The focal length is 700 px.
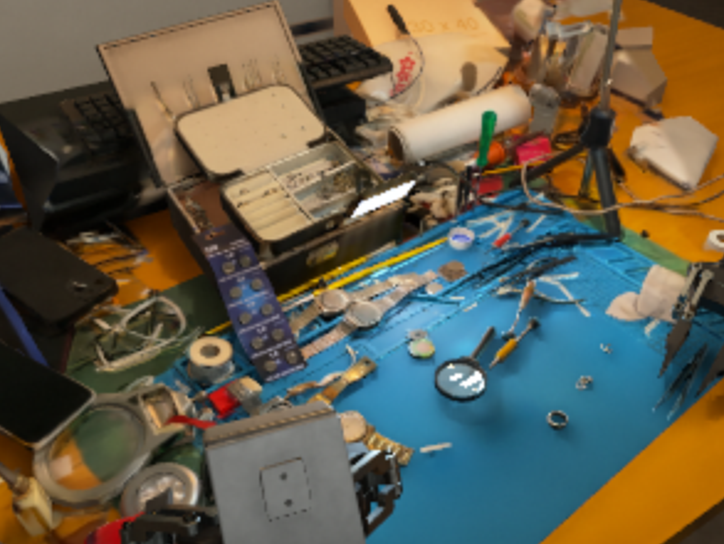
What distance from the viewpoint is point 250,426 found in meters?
0.220

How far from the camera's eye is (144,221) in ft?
2.947

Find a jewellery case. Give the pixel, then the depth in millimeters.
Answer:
(285, 134), 816 millimeters

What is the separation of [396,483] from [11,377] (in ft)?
1.362

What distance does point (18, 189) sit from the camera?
0.960 m

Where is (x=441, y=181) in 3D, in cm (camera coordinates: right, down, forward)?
(10.2, -11.6, 89.8)

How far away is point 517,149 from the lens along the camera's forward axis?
0.995 meters

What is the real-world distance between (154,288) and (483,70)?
63.1cm

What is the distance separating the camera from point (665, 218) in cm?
88.9

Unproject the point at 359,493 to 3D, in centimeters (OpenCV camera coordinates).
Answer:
(-0.1, 11.1, 35.4)

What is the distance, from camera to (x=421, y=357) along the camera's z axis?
2.292 feet

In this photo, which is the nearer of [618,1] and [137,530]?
[137,530]

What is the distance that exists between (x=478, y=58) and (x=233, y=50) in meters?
0.447

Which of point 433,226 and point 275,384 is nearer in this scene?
point 275,384

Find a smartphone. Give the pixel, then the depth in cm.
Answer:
(6, 389), 62.8 cm

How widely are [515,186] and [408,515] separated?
1.677ft

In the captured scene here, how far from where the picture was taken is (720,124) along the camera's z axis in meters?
1.085

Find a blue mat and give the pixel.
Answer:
(463,540)

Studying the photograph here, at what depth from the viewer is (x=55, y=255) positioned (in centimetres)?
78.3

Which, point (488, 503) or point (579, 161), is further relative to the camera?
point (579, 161)
